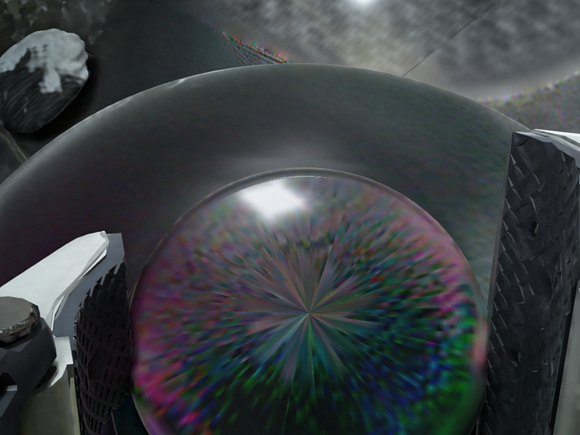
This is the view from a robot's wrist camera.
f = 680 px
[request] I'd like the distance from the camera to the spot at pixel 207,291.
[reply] 0.102m
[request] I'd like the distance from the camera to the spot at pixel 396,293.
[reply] 0.102m
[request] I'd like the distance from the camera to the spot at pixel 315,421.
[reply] 0.093m
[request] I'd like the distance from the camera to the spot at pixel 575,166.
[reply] 0.074m
